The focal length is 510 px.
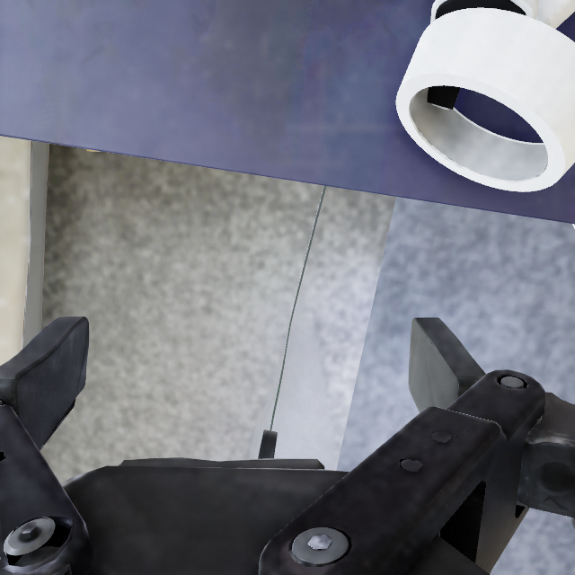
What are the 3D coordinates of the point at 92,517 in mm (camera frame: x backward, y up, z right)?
(-63, -28, -24)

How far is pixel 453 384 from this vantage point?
0.333 ft

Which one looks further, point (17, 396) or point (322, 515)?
point (17, 396)

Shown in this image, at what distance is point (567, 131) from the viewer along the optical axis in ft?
0.66

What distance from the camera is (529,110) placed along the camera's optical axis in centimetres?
19.7

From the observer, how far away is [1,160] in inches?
27.75

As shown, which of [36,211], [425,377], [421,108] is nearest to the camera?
[425,377]

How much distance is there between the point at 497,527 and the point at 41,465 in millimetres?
66

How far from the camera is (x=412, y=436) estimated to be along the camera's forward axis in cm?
6.9

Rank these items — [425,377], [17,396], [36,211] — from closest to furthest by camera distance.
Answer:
1. [17,396]
2. [425,377]
3. [36,211]

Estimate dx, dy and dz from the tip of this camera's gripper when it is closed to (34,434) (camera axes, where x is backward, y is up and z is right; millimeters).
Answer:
(40, -18, -43)

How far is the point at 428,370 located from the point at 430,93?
0.19 meters

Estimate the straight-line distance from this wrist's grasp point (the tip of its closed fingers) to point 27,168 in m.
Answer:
0.76

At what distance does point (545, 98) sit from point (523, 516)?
16.2 cm

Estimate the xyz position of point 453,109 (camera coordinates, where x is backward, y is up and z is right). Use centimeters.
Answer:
(-27.5, 9.5, 8.8)

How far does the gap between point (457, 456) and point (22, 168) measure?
2.744 ft

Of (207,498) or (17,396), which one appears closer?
(207,498)

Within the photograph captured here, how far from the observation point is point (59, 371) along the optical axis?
0.12 metres

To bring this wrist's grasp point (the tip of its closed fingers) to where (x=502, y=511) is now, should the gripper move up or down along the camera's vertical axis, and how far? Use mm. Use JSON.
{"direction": "down", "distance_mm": 22}

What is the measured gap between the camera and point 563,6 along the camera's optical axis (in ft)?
0.76

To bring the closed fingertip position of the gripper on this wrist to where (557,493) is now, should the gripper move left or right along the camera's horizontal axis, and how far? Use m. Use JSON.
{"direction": "right", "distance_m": 0.056}

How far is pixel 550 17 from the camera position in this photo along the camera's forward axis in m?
0.23

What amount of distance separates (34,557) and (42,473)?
1.3 cm

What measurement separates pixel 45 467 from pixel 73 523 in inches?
0.47

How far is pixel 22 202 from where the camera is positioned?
0.77 meters

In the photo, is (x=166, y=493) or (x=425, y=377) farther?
(x=425, y=377)

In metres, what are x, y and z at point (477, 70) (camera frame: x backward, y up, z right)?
(-0.199, 0.084, 0.073)
